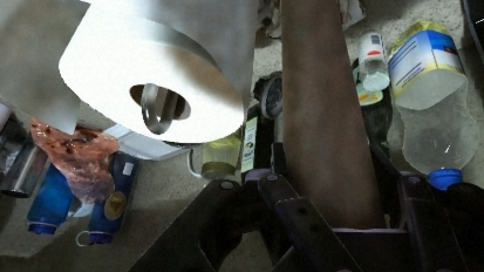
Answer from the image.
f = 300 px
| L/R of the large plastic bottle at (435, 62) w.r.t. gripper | Right |
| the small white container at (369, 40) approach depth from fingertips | 354 mm |
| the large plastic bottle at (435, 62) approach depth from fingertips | 285 mm |
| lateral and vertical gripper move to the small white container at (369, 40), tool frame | 136 mm right / 36 mm up |
